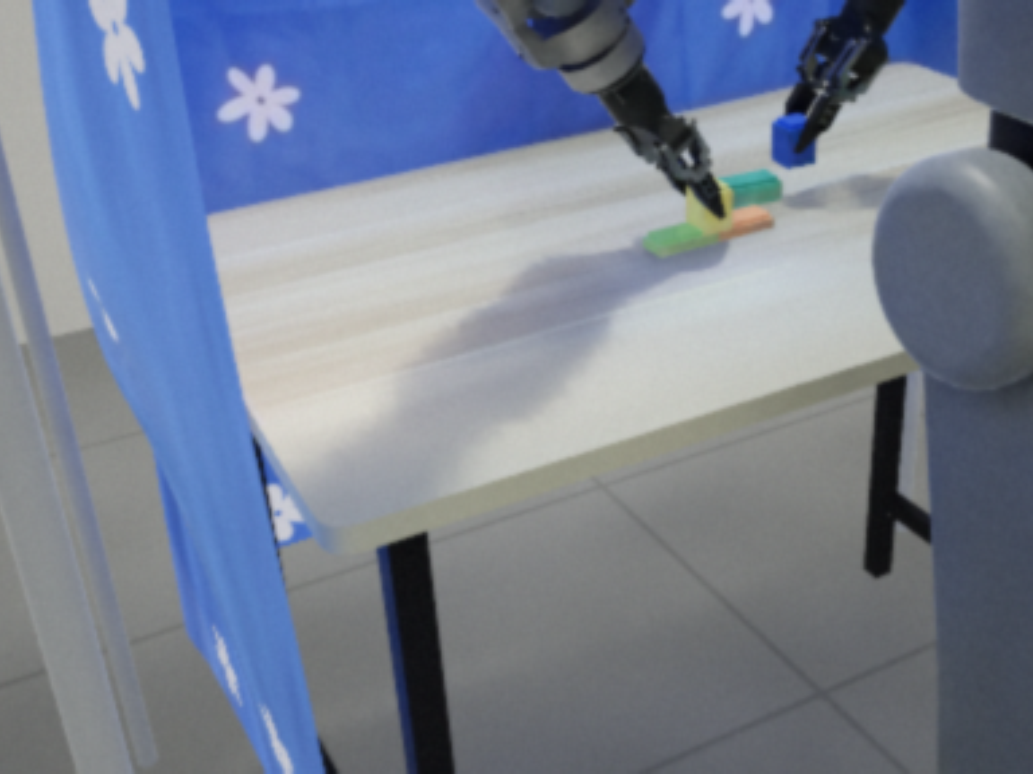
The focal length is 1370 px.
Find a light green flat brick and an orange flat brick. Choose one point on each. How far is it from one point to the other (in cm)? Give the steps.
Light green flat brick: at (663, 240), depth ≈ 124.4 cm
Orange flat brick: at (759, 216), depth ≈ 129.2 cm
Offset in the image plane ≈ 9.6 cm
Depth offset = 129.2 − 124.4 = 4.8 cm
Straight-line distance = √(offset in the image plane² + depth offset²) = √(9.6² + 4.8²) = 10.7 cm
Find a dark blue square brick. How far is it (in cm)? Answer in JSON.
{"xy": [789, 133], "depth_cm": 130.4}
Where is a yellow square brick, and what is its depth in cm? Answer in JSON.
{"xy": [692, 216], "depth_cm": 127.1}
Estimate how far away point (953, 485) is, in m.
0.896
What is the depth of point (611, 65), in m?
1.110
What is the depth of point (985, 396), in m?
0.845
